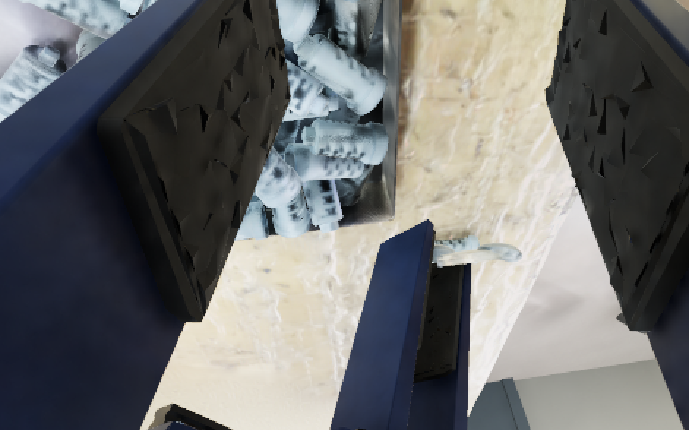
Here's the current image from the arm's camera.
Query: Estimate how far from the lens pixel (348, 9) is. A rough figure will do.
Result: approximately 0.18 m
Query: Is pixel (10, 57) less than 0.4 m away from where the picture was taken?
Result: yes
Query: What distance is pixel (69, 394) from the camera at? A rough figure will do.
Result: approximately 0.04 m
